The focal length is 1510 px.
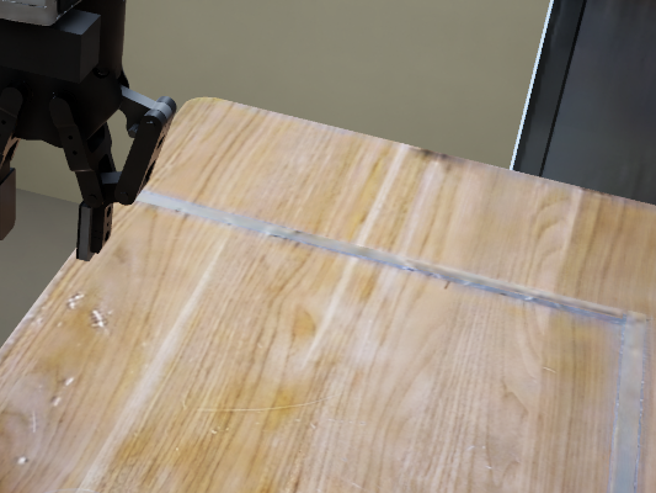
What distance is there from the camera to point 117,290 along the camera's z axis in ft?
3.94

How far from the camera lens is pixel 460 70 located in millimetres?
2651

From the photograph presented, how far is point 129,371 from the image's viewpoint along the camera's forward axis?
1.11m

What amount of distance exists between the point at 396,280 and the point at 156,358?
0.789 ft

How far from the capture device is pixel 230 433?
3.514ft

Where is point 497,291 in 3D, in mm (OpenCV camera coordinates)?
(144, 38, 1282)

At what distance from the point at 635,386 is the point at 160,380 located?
376mm

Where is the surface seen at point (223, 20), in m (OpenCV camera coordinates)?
(-0.188, -0.405, 2.701)

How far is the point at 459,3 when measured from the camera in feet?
8.50

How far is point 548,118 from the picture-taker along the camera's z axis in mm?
2729

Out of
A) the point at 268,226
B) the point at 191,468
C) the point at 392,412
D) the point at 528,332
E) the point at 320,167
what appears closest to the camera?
the point at 191,468

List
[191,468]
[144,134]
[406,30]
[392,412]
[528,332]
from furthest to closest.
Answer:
[406,30], [528,332], [392,412], [191,468], [144,134]

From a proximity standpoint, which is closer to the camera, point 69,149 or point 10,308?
point 69,149

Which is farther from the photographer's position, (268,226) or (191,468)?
(268,226)

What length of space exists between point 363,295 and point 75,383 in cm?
27.0

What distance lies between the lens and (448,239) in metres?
1.34

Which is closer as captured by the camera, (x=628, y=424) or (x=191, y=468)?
(x=191, y=468)

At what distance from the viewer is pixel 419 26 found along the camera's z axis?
262.7 cm

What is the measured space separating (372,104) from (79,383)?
1.69 metres

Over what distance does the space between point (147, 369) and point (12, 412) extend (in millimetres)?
111

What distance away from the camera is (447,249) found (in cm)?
132.8

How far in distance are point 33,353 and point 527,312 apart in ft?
1.35

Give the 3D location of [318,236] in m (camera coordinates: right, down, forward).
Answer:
(-0.009, -0.009, 1.315)
